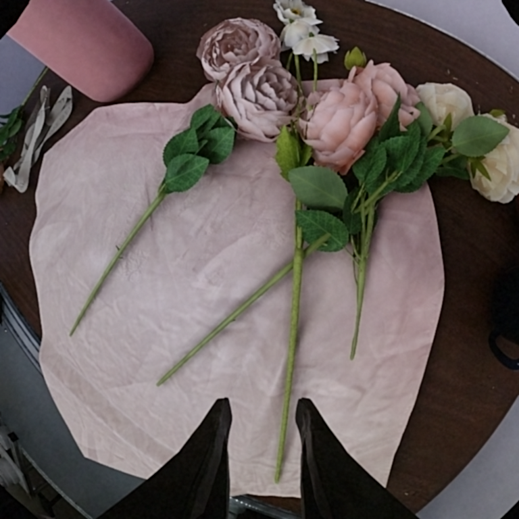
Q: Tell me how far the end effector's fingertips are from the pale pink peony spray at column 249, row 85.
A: ~22.6 centimetres
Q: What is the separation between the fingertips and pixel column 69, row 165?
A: ~38.0 centimetres
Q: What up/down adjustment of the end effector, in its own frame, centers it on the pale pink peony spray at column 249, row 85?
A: 15.7 centimetres up
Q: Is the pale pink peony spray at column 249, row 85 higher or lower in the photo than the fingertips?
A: higher
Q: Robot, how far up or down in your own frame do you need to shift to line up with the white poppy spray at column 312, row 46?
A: 22.2 centimetres up
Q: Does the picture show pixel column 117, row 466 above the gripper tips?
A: no
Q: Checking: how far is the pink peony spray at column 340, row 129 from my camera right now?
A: ~17.0 centimetres
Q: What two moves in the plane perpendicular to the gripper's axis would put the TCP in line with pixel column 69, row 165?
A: 27.5 centimetres left, then 10.9 centimetres up
